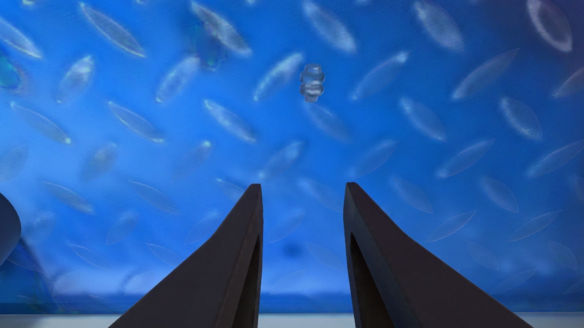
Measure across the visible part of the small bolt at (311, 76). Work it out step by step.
Real span ≈ 1.7 cm
Edges: (311, 102), (312, 63)
Span in the image = sqrt((312 - 311)^2 + (102 - 63)^2) = 39 px
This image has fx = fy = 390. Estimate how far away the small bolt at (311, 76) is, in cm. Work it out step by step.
Distance from the camera = focal length * real span / span in the image = 390 * 1.7 / 39 = 17.0 cm
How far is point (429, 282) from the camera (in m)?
0.066
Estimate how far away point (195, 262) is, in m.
0.073
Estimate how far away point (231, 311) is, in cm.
6.9
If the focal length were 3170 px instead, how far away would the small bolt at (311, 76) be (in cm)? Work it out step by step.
Distance from the camera = focal length * real span / span in the image = 3170 * 1.7 / 39 = 138.2 cm
